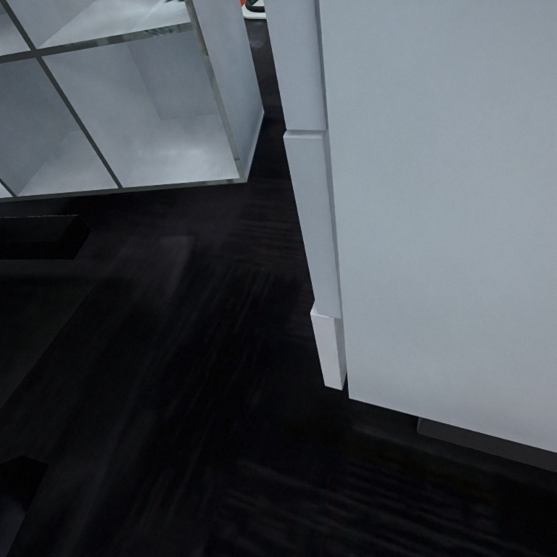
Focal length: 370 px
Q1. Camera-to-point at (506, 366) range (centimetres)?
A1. 23.6 centimeters.

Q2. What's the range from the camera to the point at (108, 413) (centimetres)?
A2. 53.3 centimeters.

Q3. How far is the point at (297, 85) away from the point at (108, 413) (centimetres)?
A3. 53.7 centimeters.

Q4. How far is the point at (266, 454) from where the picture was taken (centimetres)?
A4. 46.1 centimeters.

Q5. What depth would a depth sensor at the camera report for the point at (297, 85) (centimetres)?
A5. 14.4 centimeters.

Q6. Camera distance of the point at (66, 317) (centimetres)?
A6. 66.4 centimeters.

